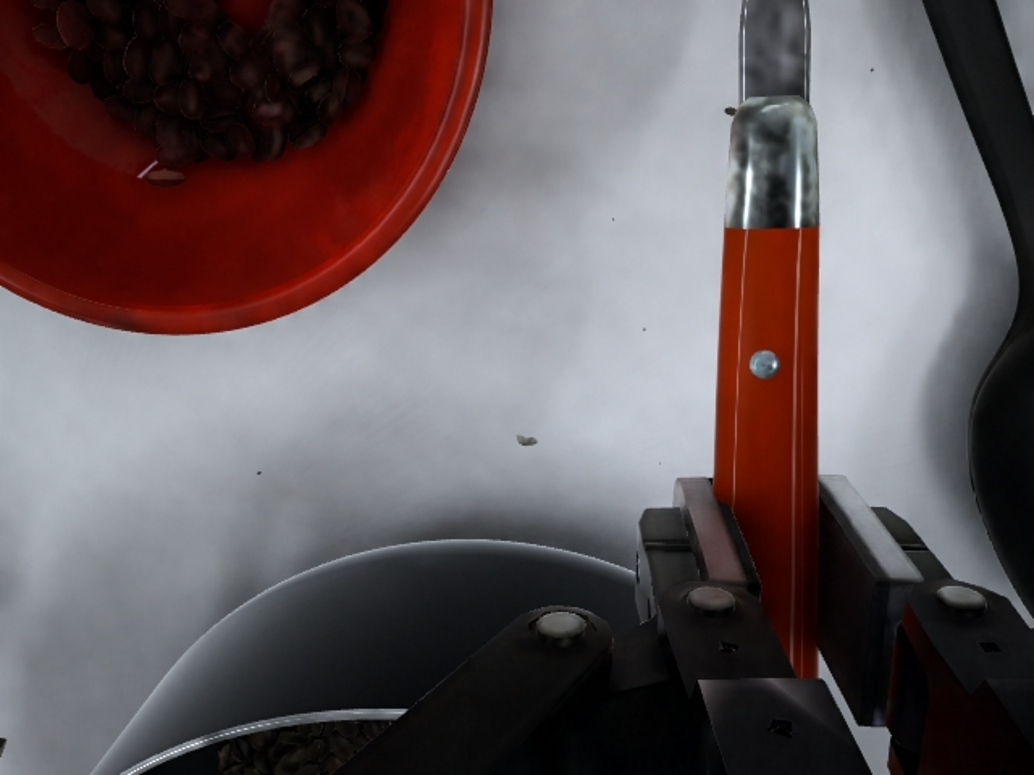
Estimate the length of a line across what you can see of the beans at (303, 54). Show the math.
Actual size ≈ 3.1 cm
Edge pixels: (260, 26), (360, 90)
Apparent size = sqrt((360 - 260)^2 + (90 - 26)^2) = 119 px
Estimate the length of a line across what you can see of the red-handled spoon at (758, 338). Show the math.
Actual size ≈ 1.4 cm
Edge pixels: (717, 338), (818, 339)
Apparent size = sqrt((818 - 717)^2 + (339 - 338)^2) = 101 px
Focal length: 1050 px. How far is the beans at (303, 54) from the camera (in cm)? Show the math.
Depth = focal length * actual size / apparent size = 1050 * 3.1 / 119 = 27.4 cm
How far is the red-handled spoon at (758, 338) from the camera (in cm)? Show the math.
Depth = focal length * actual size / apparent size = 1050 * 1.4 / 101 = 14.6 cm
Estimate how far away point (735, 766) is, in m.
0.088
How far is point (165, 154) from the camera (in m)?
0.287
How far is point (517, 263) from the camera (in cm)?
30.0
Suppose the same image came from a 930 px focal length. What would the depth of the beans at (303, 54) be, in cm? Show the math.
Depth = focal length * actual size / apparent size = 930 * 3.1 / 119 = 24.2 cm
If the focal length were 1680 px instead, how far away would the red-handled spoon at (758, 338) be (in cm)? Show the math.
Depth = focal length * actual size / apparent size = 1680 * 1.4 / 101 = 23.3 cm
